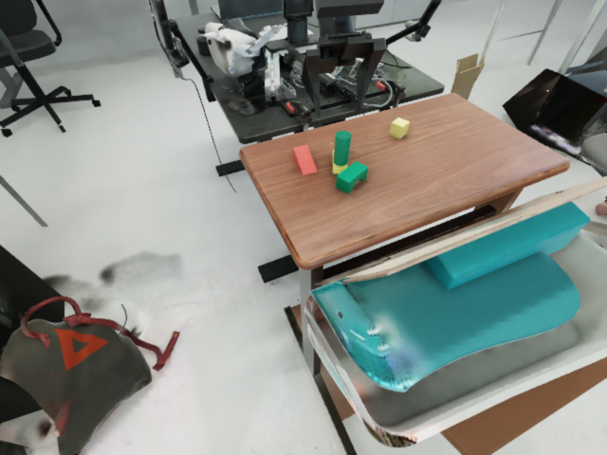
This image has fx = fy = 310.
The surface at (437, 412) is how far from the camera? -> Approximately 42.6 cm
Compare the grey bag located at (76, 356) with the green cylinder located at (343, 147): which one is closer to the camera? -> The green cylinder
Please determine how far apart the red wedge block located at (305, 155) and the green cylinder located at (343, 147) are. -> Approximately 8.8 cm
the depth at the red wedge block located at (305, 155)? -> Approximately 62.7 cm
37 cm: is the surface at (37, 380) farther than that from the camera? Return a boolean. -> True
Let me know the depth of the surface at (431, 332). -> Approximately 40.0 cm
